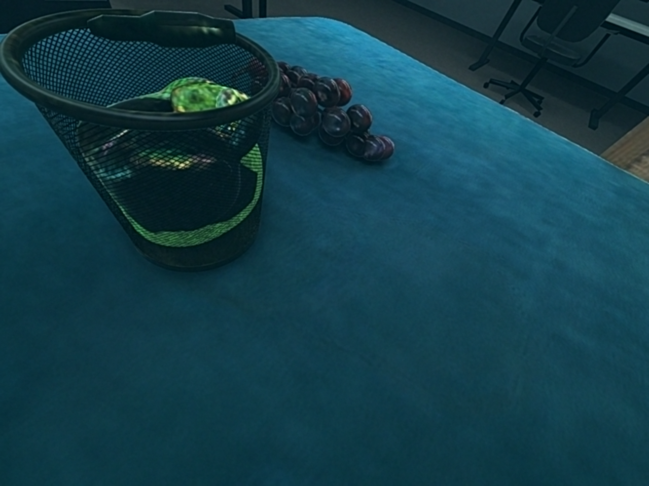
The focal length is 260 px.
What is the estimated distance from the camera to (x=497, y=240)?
8.78 inches

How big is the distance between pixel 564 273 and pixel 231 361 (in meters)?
0.27

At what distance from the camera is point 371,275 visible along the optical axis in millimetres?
176

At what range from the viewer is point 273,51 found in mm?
363

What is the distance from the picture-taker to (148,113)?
73 mm

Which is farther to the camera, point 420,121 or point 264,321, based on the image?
point 420,121

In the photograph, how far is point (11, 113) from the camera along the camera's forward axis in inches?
7.72

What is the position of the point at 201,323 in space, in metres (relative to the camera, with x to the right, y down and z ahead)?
(-0.066, 0.043, 0.136)

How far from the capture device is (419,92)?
15.11 inches

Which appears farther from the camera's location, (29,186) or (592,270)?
(592,270)

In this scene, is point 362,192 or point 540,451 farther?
point 362,192

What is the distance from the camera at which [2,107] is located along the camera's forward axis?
0.648 ft

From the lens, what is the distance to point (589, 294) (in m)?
0.21

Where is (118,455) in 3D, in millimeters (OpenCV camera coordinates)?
(-82, 85, 102)

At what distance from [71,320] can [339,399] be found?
0.14 metres

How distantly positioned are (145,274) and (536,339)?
251mm

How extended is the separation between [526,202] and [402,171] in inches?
5.39
